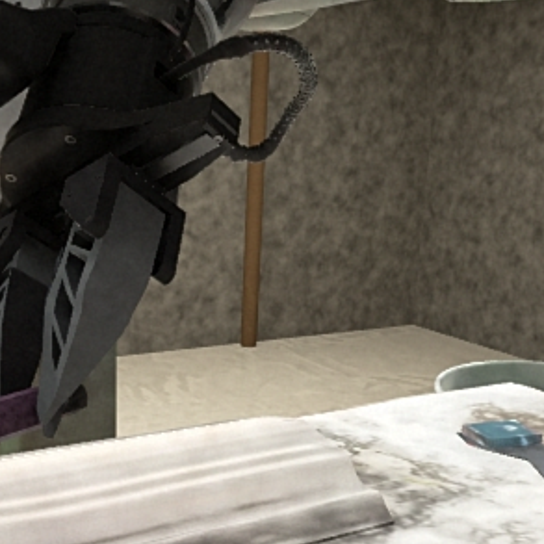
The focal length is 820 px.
Query: Tell me the distance from the viewpoint to the small blue block at 500,437.
A) 6.2 inches B) 21.5 inches C) 40.0 inches D) 11.6 inches
Result: B) 21.5 inches
Query: Is pixel 218,487 set back farther from the camera than pixel 60,312?
A) No B) Yes
Result: B) Yes
Query: Of pixel 62,301 and pixel 188,543, is the latter farther from the camera?
A) No B) Yes
Result: B) Yes
Query: Which is further into the scene, pixel 13,491 or pixel 153,134?
A) pixel 153,134 B) pixel 13,491
Result: B) pixel 13,491
Query: Please give distance of pixel 13,491 from the small blue block at 500,437.
A) 7.9 inches B) 20.2 inches C) 12.6 inches
Result: C) 12.6 inches
